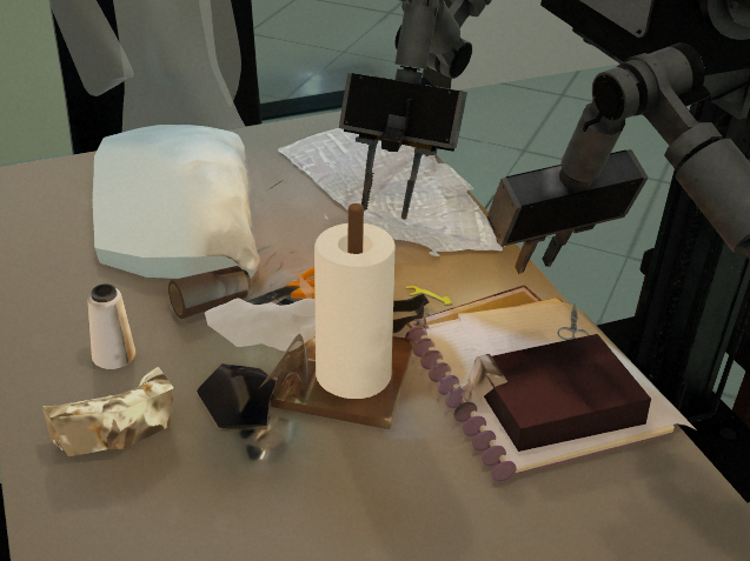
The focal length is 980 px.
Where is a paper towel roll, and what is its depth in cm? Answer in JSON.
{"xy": [351, 300], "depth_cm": 111.9}
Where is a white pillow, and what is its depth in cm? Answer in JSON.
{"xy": [174, 179], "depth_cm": 149.6}
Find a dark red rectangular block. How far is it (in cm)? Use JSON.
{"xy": [579, 385], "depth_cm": 116.5}
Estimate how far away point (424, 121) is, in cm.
131.4
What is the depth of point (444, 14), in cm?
139.8
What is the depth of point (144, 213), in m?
1.462
